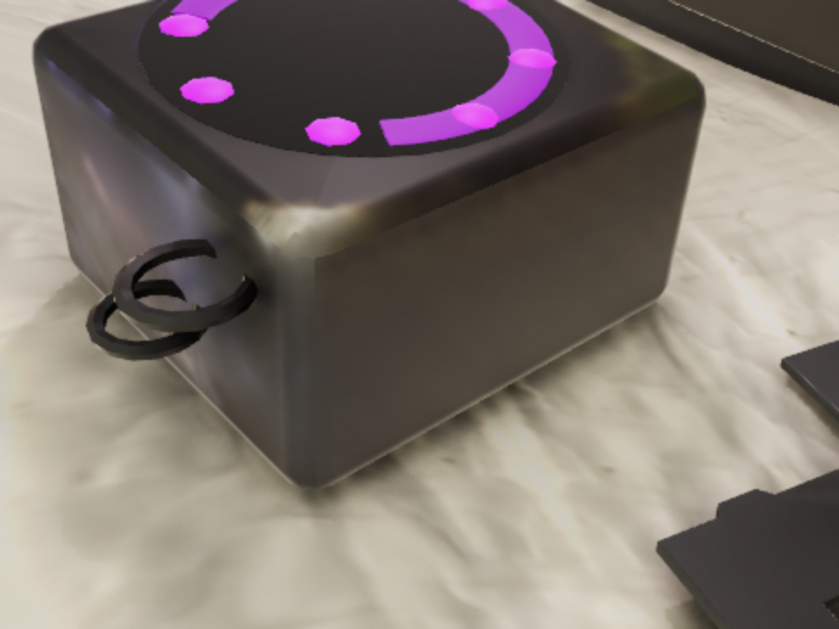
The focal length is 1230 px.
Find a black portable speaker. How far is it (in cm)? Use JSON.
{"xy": [441, 250], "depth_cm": 19.6}
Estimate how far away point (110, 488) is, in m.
0.210
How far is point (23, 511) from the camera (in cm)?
20.4
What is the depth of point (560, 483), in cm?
22.0
